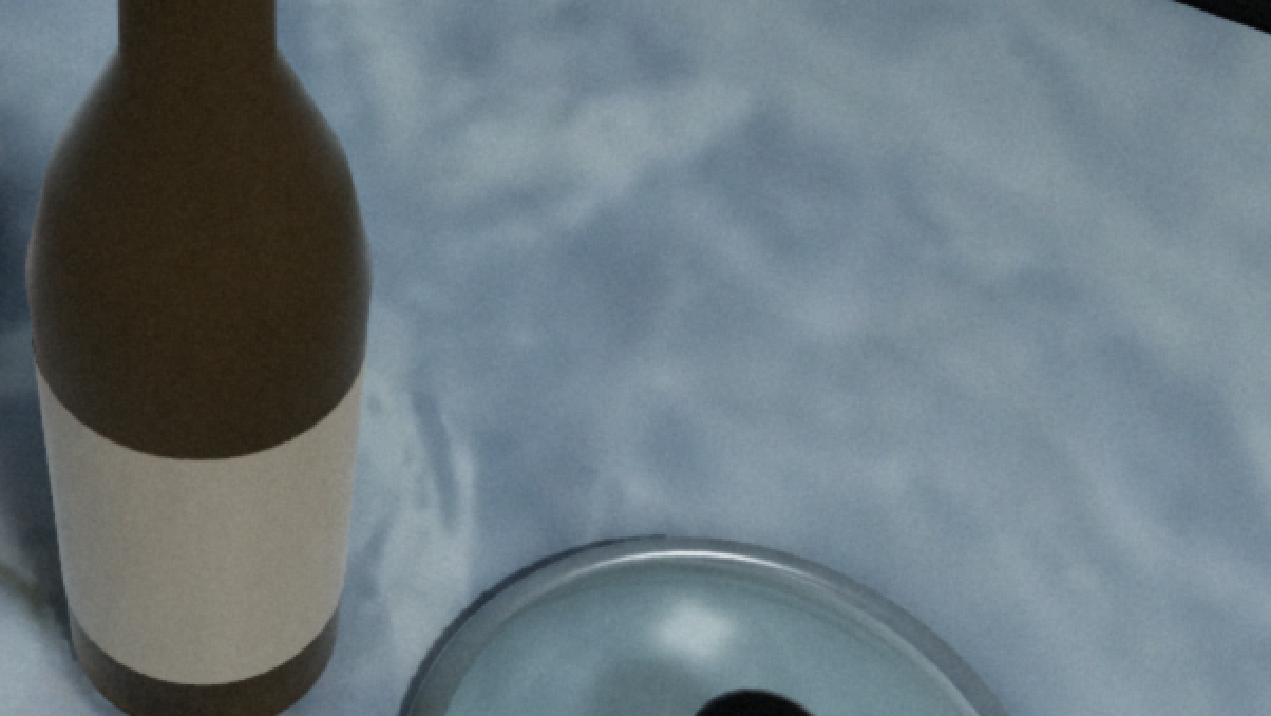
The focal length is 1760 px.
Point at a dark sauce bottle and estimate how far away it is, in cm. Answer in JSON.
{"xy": [241, 358], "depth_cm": 33.2}
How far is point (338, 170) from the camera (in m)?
0.335
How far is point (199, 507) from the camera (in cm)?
36.3
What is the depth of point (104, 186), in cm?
31.7
